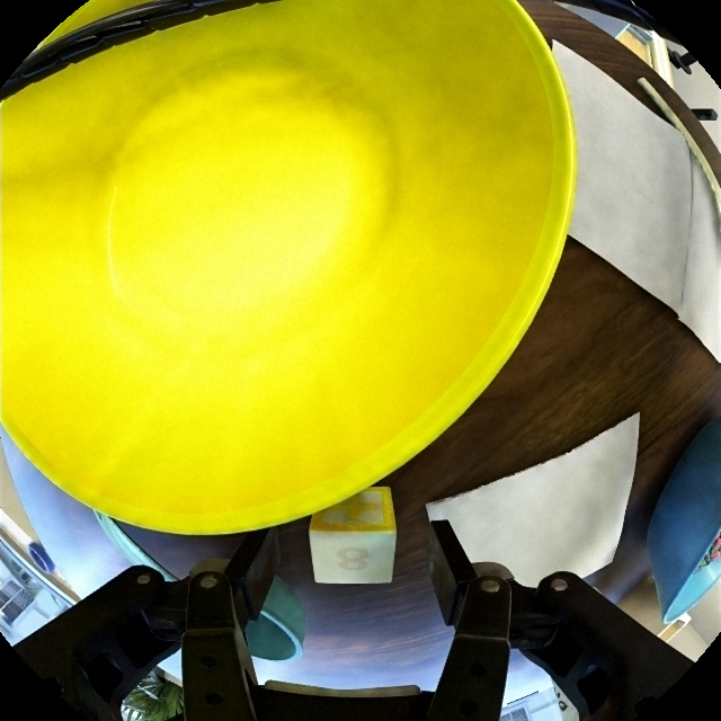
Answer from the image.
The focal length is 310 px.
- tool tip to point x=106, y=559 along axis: 2.5 centimeters
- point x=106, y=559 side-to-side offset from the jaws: 17.9 centimeters left
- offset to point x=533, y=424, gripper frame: 7.7 centimeters right / 4.2 centimeters up / 0.8 centimeters forward
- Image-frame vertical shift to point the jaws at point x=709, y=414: up
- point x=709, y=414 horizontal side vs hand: right
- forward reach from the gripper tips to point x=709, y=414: 1.1 centimeters
